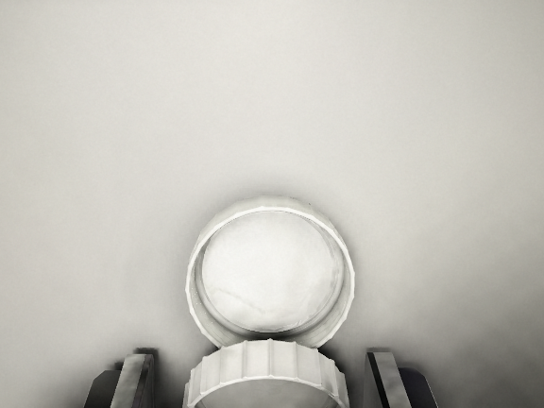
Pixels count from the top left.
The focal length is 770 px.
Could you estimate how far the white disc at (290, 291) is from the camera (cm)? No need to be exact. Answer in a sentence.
It's about 19cm away.

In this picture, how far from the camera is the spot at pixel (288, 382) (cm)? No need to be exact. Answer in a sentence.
The spot at pixel (288, 382) sits about 19cm away.

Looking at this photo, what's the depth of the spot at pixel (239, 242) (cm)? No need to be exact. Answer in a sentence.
That's 19cm.

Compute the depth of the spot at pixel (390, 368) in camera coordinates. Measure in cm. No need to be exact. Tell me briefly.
Depth: 19cm.

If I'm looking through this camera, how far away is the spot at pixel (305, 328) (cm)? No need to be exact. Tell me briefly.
Close to 20cm.

